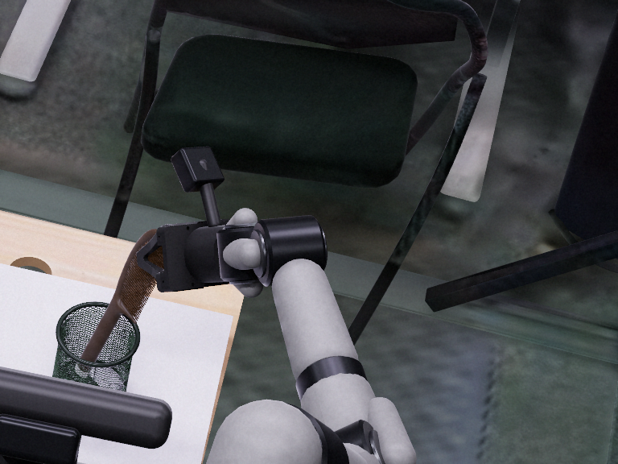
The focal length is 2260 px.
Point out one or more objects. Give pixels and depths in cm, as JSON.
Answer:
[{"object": "black chair", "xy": [245, 89], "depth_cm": 315.3}, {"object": "black mesh cup", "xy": [61, 366], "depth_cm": 248.6}]

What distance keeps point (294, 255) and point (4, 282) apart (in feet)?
1.790

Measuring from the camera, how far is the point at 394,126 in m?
3.154

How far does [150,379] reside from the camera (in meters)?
2.497

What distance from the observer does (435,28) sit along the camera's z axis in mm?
2933

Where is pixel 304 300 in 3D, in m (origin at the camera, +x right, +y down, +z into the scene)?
(-0.004, 0.063, 2.086)

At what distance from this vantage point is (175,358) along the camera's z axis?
252.3cm

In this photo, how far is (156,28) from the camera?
3.084 m

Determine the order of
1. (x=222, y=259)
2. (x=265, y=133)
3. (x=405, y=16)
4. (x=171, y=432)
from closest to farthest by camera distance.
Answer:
(x=222, y=259) → (x=171, y=432) → (x=405, y=16) → (x=265, y=133)

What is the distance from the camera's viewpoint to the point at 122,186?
3171 mm

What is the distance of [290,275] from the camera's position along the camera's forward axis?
2.107 m

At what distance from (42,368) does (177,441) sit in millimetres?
174

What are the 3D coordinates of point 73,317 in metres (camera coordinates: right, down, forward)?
(-0.254, 0.092, 2.431)

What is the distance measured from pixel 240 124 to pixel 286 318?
104.3 cm

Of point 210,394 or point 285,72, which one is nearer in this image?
point 210,394

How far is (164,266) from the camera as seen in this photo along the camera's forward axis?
2.261 metres

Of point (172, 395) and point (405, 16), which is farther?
point (405, 16)

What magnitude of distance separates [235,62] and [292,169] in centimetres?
20.1
